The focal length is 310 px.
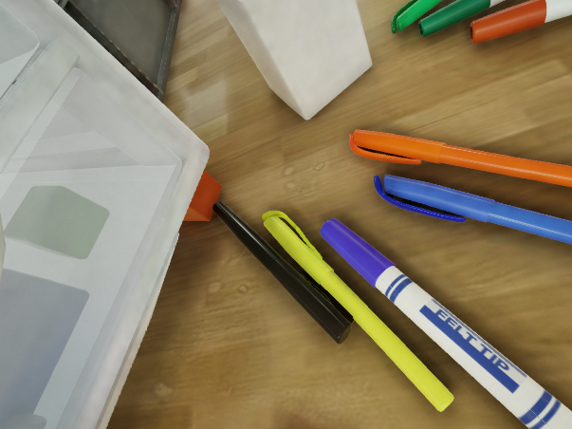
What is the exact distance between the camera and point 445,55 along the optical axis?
8.43 inches

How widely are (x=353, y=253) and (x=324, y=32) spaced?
144 mm

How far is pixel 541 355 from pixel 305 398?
4.10 inches

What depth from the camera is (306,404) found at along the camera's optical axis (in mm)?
156

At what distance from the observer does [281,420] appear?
158 millimetres

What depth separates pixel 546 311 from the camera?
0.131 m

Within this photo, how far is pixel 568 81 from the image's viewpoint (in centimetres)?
16.9

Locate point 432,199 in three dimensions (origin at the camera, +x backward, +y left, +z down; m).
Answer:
(-0.163, -0.076, -0.008)

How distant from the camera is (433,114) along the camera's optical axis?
0.198 metres

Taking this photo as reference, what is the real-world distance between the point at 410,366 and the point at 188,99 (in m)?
0.322

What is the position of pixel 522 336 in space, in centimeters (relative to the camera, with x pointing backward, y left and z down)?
(-13.1, -9.9, 5.1)

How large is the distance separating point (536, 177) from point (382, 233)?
0.077 meters

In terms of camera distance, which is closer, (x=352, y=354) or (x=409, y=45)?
(x=352, y=354)

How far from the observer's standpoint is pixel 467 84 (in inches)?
7.73

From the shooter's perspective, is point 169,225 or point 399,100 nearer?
point 169,225

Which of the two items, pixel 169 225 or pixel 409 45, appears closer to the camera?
pixel 169 225

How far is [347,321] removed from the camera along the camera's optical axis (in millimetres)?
155
